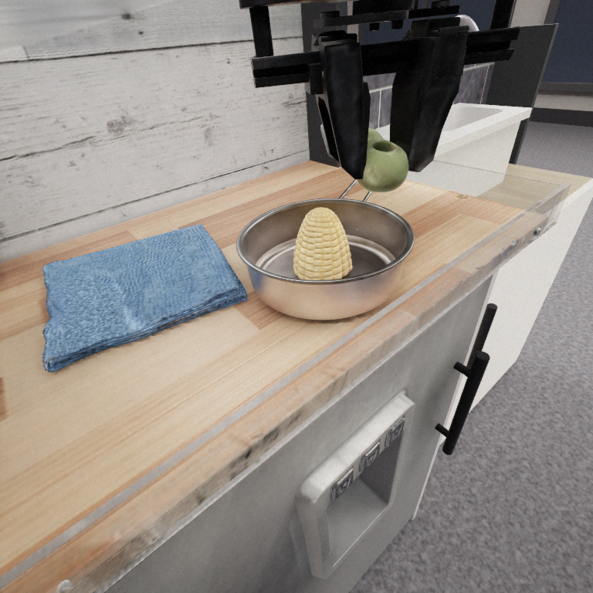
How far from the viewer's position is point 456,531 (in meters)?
0.601

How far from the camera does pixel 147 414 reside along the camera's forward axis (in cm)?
14.0

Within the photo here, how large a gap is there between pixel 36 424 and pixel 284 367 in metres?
0.105

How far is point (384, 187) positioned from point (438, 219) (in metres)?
0.132

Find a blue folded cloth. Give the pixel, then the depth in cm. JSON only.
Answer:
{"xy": [127, 285], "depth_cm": 20.4}

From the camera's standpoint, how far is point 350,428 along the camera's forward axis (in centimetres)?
23.6

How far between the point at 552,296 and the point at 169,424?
4.169 ft

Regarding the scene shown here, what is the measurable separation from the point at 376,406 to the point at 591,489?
2.260ft

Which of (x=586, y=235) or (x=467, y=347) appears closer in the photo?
(x=467, y=347)

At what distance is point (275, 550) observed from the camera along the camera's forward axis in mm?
246

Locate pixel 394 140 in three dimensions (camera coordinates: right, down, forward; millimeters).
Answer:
(44, -71, 154)

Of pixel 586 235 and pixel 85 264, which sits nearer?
pixel 85 264

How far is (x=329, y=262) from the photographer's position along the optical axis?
187 mm

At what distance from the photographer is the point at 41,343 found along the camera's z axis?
7.09 inches

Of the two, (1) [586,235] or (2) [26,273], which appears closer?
(2) [26,273]

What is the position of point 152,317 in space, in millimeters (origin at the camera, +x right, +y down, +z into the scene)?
(-76, 11, 178)

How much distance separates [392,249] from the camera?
20.8 centimetres

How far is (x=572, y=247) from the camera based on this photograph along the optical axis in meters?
1.279
